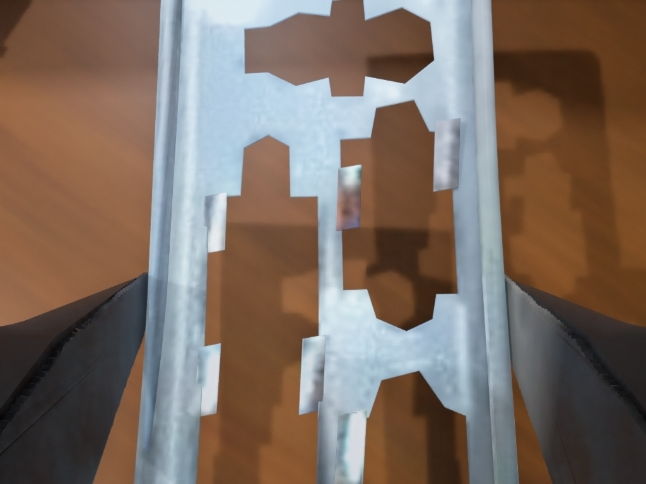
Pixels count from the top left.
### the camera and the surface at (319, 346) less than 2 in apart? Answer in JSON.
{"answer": false}

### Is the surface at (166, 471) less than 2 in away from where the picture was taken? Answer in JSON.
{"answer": false}

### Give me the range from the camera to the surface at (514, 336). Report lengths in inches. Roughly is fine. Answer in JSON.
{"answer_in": 4}

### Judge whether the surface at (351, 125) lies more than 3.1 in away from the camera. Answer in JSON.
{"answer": true}

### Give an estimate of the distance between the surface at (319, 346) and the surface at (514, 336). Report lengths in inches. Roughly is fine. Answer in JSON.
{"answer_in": 1}

